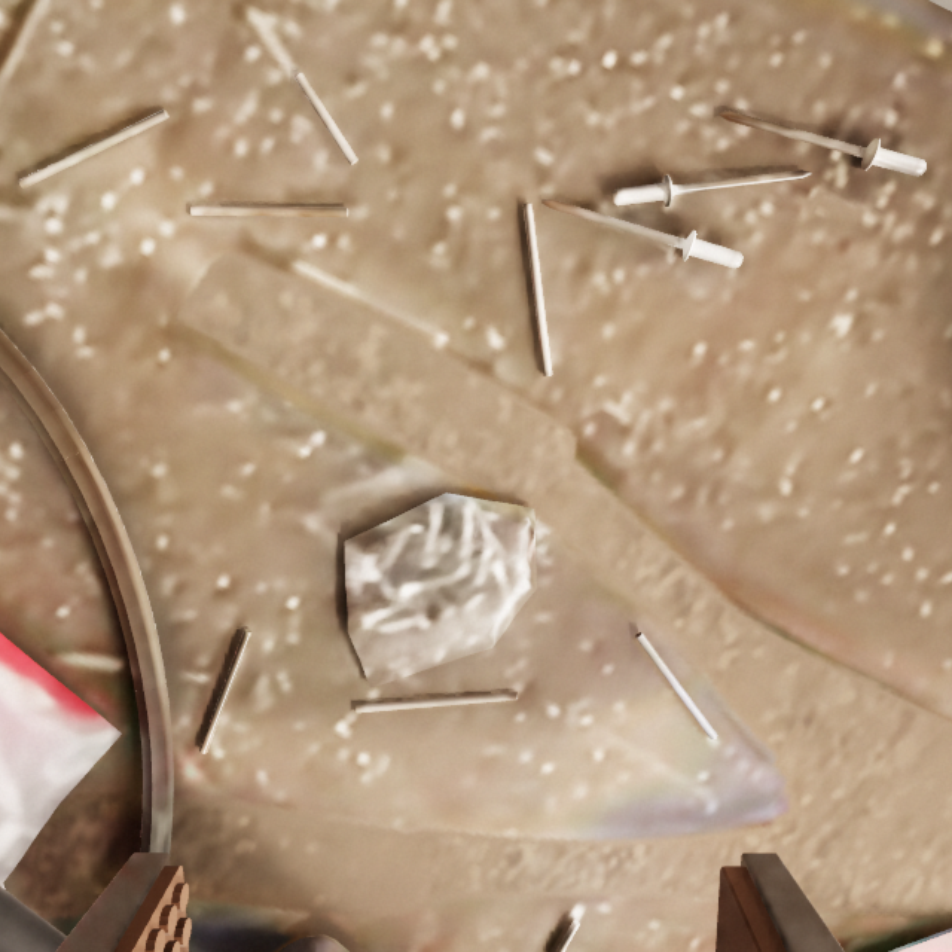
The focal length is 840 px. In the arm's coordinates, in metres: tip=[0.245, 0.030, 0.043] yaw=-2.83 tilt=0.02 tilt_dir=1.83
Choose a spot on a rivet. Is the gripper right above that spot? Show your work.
Rivet: at (652, 192)
Going straight down, the gripper lands at: (468, 660)
Gap right in the image ≈ 0.036 m
Gap up in the image ≈ 0.100 m
Image right, in the arm's axes = (cos(yaw), sin(yaw)) = (cos(-2.83), sin(-2.83)) = (-0.952, -0.307)
Image up, in the arm's axes = (-sin(yaw), cos(yaw)) = (0.307, -0.952)
Move = gap right × image right + gap up × image up = 0.036 × (-0.952, -0.307) + 0.100 × (0.307, -0.952) = (-0.004, -0.106) m
Goal = tip + move = (0.245, 0.030) + (-0.004, -0.106) = (0.241, -0.076) m
Distance to move = √((-0.004)² + (-0.106)²) = 0.106 m
Lined up (within 0.02 m)? 0.106 ≥ 0.02, so no
